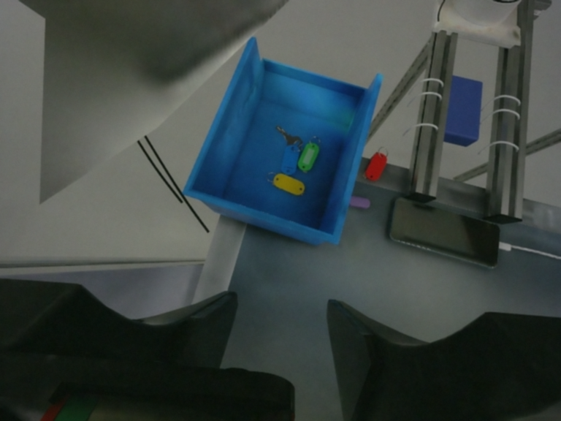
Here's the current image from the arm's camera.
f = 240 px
Along the viewing direction, how far away is the surface at x=458, y=118? I need it in cm. Answer in a sentence. The photo places the surface at x=458, y=118 at a depth of 37.2 centimeters.
Quick check: how far is the blue parts bin at x=241, y=145 from the red key tag at x=380, y=164? I need it in cm. Reply in plain English. Straight-line distance, the blue parts bin at x=241, y=145 to the red key tag at x=380, y=164: 21.6 centimeters.
how far apart the phone at x=424, y=221 and the surface at x=514, y=273
I need it in cm. Answer in a sentence. In the real scene, the phone at x=424, y=221 and the surface at x=514, y=273 are separated by 14.9 centimeters, point to point.
Less than 30 centimeters from the camera: is that where the red key tag at x=380, y=164 is? No.
